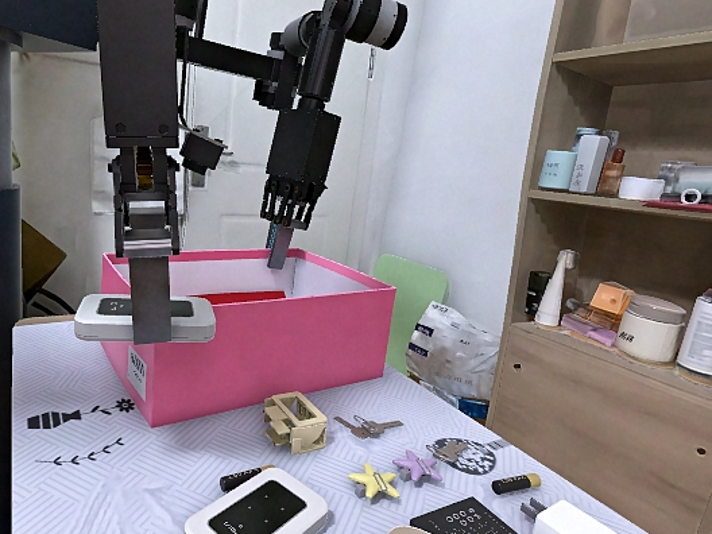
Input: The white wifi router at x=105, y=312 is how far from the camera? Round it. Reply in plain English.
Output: It's roughly 29 centimetres from the lens.
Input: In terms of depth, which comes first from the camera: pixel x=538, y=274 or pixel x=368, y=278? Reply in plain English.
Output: Pixel x=368, y=278 sits closer.
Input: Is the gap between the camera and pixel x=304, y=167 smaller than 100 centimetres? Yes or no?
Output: Yes.
